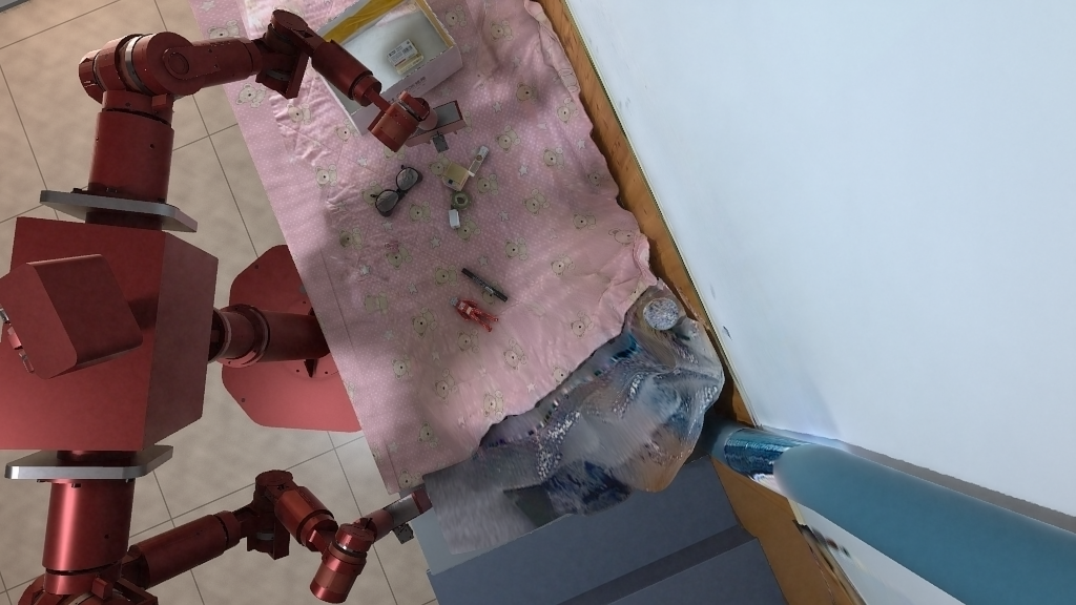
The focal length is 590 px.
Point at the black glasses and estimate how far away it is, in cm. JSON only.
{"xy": [390, 204], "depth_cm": 147.7}
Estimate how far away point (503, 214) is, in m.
1.498
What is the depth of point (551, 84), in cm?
149.4
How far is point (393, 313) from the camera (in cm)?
148.1
